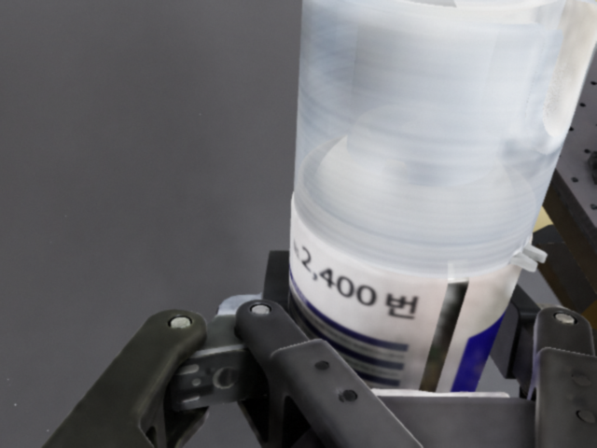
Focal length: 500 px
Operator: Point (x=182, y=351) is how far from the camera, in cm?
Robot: 10.5cm.
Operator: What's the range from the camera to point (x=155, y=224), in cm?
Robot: 40.5cm.
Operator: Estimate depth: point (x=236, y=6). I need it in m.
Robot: 0.614m.
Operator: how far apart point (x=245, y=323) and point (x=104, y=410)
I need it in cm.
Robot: 3.7cm.
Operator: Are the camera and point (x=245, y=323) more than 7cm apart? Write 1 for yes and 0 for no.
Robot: 1
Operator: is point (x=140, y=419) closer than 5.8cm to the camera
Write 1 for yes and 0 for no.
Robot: 0
